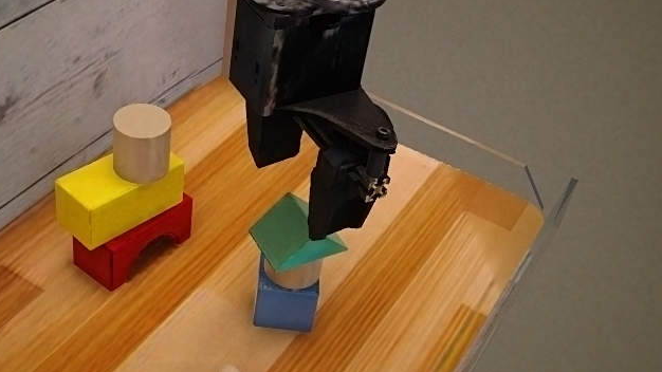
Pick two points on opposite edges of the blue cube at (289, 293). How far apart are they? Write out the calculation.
Actual size: about 3.1 cm
Endpoints: (255, 289), (318, 297)
Apparent size = sqrt((318 - 255)^2 + (297 - 289)^2) = 64 px
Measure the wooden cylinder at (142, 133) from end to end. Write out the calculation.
Actual size: about 4.0 cm
Endpoints: (142, 103), (142, 183)
Apparent size = 183 - 103 = 80 px
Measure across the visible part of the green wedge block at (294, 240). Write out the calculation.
Actual size: about 3.2 cm
Endpoints: (267, 211), (313, 260)
Apparent size = sqrt((313 - 267)^2 + (260 - 211)^2) = 67 px
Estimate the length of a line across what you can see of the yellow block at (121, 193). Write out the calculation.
Actual size: about 3.8 cm
Endpoints: (103, 157), (137, 224)
Apparent size = sqrt((137 - 103)^2 + (224 - 157)^2) = 75 px
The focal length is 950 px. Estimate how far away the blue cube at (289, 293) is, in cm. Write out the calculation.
Depth = focal length * actual size / apparent size = 950 * 3.1 / 64 = 46.0 cm
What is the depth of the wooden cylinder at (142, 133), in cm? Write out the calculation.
Depth = focal length * actual size / apparent size = 950 * 4.0 / 80 = 47.5 cm
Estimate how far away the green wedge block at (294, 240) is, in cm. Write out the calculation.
Depth = focal length * actual size / apparent size = 950 * 3.2 / 67 = 45.4 cm
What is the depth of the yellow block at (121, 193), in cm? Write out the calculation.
Depth = focal length * actual size / apparent size = 950 * 3.8 / 75 = 48.1 cm
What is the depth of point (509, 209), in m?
0.589
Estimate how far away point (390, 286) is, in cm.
52.4
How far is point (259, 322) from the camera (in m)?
0.486
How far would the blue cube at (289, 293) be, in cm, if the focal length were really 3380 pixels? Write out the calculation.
Depth = focal length * actual size / apparent size = 3380 * 3.1 / 64 = 163.7 cm
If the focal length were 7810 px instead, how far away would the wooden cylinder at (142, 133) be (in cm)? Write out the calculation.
Depth = focal length * actual size / apparent size = 7810 * 4.0 / 80 = 390.5 cm
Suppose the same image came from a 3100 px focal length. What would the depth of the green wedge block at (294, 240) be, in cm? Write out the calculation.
Depth = focal length * actual size / apparent size = 3100 * 3.2 / 67 = 148.1 cm
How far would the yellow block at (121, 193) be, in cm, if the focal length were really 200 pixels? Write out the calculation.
Depth = focal length * actual size / apparent size = 200 * 3.8 / 75 = 10.1 cm
